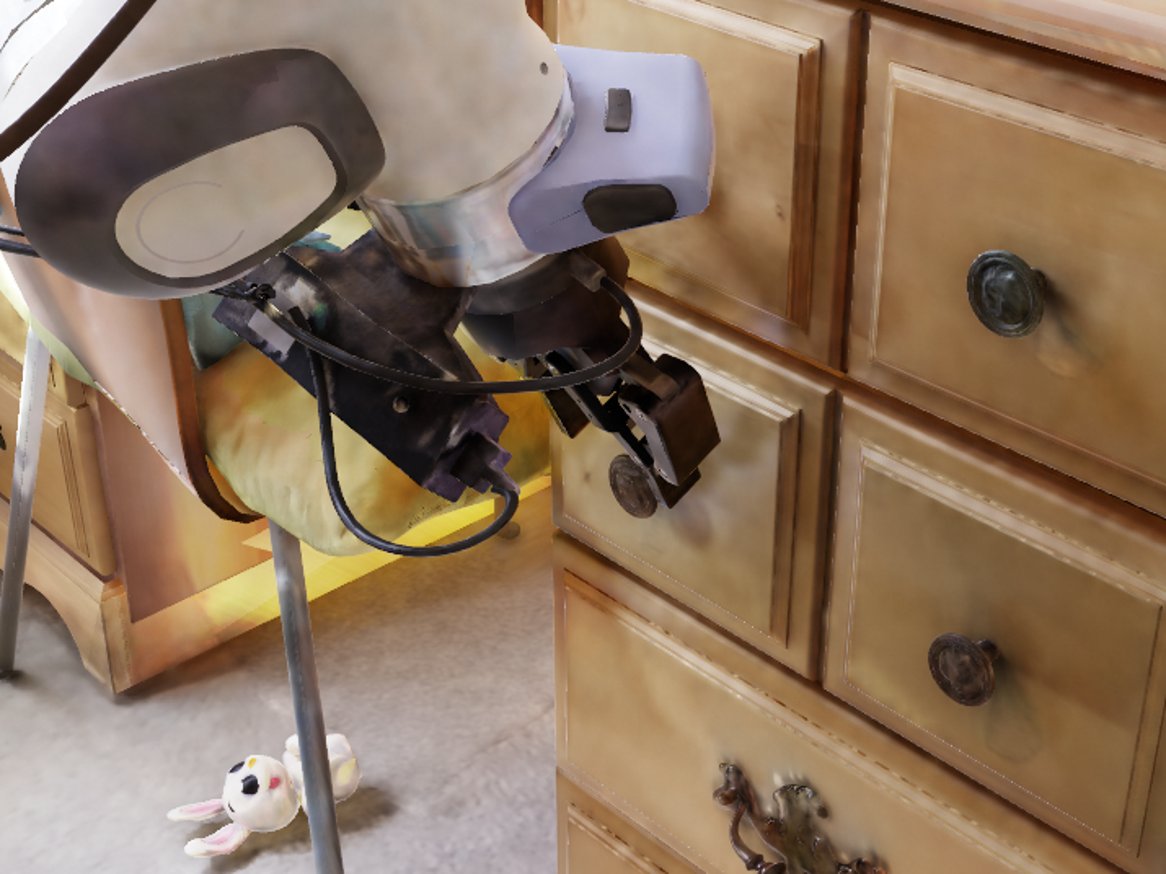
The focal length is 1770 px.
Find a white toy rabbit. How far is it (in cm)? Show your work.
Location: (268, 799)
Edge pixels: (228, 769), (259, 831)
Span in pixels = sqrt((259 - 228)^2 + (831 - 769)^2) = 69 px
Physical span ≈ 5.0 cm
Distance = focal length * physical span / span in pixels = 1770 * 5.0 / 69 = 128.3 cm
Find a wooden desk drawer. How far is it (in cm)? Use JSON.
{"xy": [1028, 188], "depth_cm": 61.4}
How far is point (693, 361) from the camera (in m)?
0.776
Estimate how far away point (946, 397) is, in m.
0.681
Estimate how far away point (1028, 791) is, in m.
0.716
